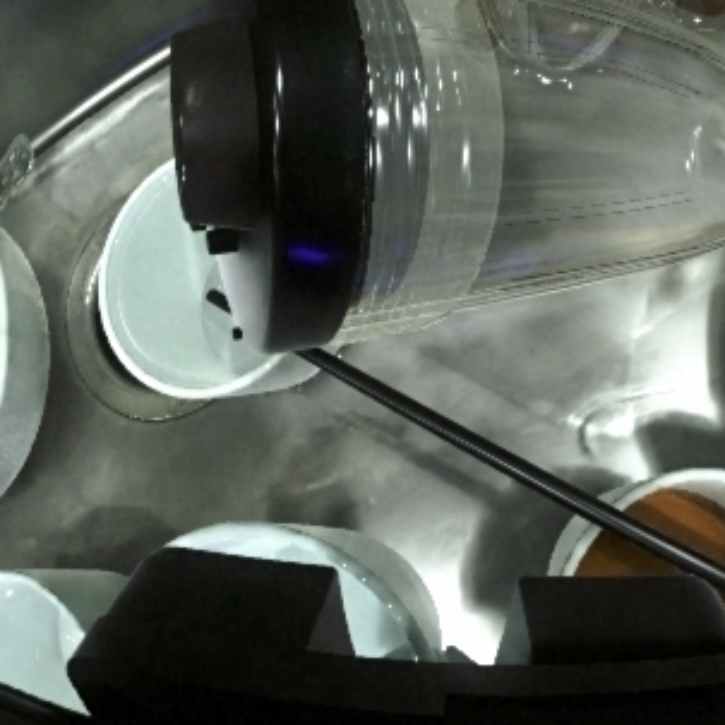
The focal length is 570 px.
How far is the point at (337,207) from me, looking through this camera, in mm? Use a full sentence.
Answer:
In this image, the depth of the point at (337,207) is roughly 87 millimetres.
What's the depth to the point at (243,32), in mm? Use a full sentence.
Answer:
The depth of the point at (243,32) is 81 millimetres.
Let me know whether the point at (231,174) is farther from the camera than 50 millimetres. Reply YES or NO.
Answer:
YES.
30 millimetres: is the point at (342,75) farther than that from the camera? Reply YES or NO.
Answer:
YES.
